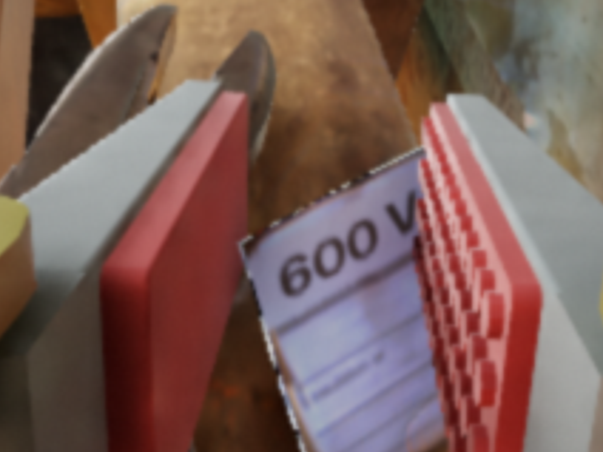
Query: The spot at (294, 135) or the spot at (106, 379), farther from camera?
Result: the spot at (294, 135)
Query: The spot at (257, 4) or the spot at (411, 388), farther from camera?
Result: the spot at (257, 4)
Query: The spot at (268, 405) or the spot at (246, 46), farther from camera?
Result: the spot at (246, 46)
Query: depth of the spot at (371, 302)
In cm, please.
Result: 10.9 centimeters
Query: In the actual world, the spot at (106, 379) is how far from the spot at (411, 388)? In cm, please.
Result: 6.3 centimeters
